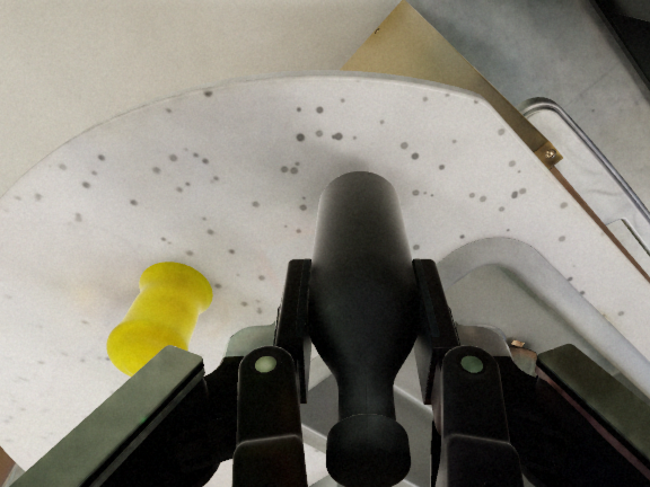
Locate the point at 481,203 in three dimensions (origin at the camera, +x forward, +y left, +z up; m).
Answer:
(0.193, -0.067, 0.017)

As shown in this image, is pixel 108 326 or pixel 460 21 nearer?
pixel 108 326

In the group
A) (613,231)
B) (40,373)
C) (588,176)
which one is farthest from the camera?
(613,231)

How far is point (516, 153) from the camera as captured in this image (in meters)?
0.18

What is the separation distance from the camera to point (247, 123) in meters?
0.18

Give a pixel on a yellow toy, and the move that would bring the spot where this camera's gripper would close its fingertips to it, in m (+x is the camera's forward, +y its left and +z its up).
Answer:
(167, 299), offset (0.058, 0.079, -0.012)

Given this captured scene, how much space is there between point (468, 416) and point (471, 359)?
0.01m

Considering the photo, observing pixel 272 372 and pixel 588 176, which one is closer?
pixel 272 372

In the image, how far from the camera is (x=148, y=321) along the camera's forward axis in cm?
18.4

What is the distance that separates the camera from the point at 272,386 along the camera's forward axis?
0.304ft

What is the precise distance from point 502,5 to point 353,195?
643 mm

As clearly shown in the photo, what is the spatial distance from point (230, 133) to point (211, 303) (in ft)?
0.30

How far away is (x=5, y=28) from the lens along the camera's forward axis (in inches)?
27.46

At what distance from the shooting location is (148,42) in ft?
2.29

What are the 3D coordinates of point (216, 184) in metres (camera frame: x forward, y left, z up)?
(0.193, 0.045, 0.025)

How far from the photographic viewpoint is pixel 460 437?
0.08m

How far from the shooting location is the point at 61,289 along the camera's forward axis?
0.747 ft

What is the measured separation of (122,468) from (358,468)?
0.04m

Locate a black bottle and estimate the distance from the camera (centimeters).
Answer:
[365,338], 10.7 centimeters
